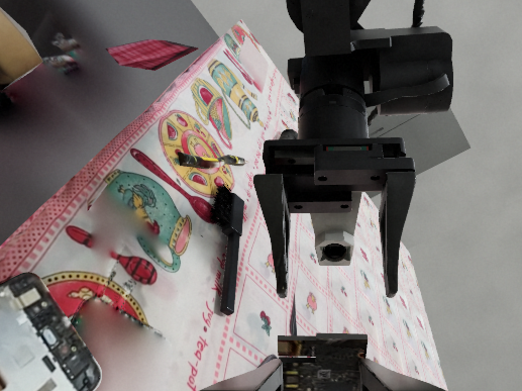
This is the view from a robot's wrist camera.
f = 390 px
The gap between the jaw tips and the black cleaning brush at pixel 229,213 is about 8.9 inches.
